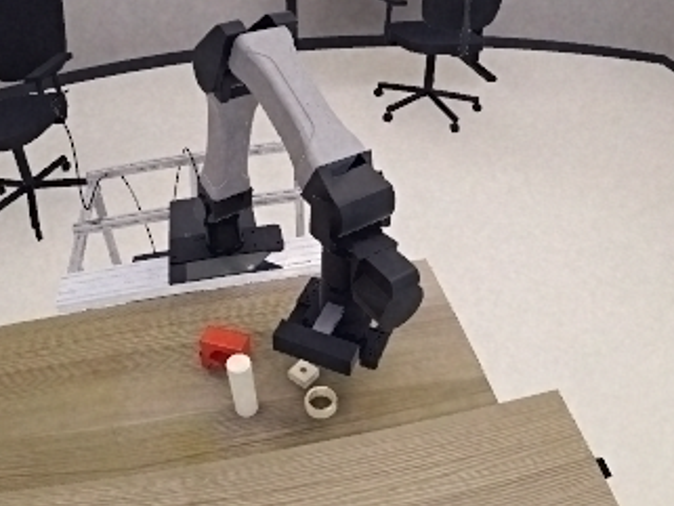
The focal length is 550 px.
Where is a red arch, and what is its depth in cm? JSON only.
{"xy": [232, 347], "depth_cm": 68.9}
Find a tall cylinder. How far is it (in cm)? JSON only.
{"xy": [248, 404], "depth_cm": 66.9}
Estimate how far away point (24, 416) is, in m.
0.674
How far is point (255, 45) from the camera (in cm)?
51.4
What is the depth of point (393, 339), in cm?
78.2
